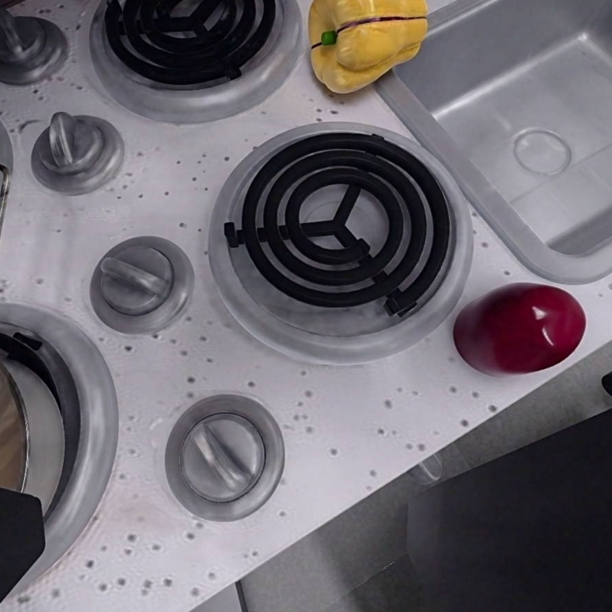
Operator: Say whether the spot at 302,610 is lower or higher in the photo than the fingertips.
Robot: lower
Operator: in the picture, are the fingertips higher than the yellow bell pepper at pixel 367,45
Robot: no
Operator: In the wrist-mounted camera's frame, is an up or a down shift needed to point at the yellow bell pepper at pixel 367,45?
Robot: up
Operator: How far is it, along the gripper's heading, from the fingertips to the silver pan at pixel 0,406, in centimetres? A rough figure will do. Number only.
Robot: 8
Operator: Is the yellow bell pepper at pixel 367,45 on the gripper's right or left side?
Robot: right
